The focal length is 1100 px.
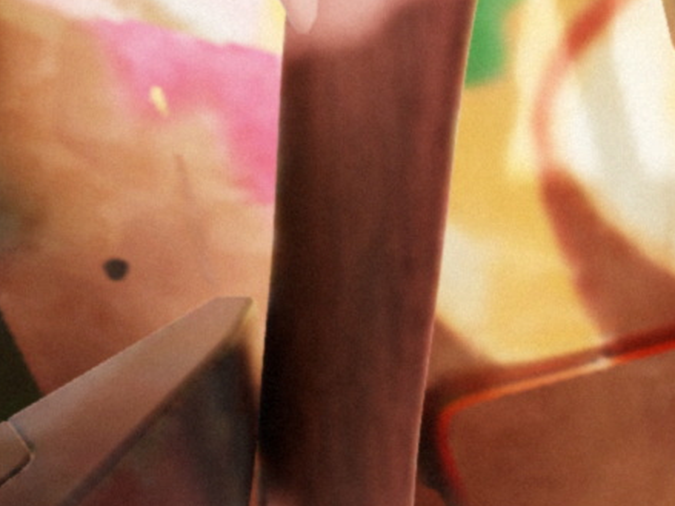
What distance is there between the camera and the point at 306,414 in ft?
0.334

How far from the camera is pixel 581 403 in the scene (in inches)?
8.40

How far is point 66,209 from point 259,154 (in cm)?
3.7

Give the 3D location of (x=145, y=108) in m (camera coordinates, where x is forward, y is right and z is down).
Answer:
(0.194, -0.033, -0.025)

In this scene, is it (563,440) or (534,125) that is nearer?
(534,125)

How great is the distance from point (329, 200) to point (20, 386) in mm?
145

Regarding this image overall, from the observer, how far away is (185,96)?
193mm

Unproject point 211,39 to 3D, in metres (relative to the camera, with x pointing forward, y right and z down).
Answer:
(0.188, -0.021, -0.036)

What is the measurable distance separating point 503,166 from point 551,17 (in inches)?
1.08

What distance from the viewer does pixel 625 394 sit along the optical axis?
212 millimetres

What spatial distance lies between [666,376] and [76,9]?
127mm

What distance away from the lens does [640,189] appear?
19.4 cm

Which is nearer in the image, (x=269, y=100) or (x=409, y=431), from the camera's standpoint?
(x=409, y=431)

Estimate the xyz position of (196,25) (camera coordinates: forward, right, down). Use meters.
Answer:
(0.187, -0.024, -0.038)

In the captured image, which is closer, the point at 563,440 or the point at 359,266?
the point at 359,266

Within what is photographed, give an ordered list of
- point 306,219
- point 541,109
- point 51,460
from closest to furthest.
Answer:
point 51,460 → point 306,219 → point 541,109

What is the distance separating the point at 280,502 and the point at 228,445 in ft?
0.045

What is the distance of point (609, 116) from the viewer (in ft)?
0.620

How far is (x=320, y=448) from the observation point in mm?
103

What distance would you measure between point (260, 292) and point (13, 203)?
0.156 feet

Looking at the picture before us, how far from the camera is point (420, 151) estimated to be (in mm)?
91

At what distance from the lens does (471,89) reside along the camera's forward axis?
0.619 feet

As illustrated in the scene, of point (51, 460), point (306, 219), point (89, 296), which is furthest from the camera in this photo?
point (89, 296)
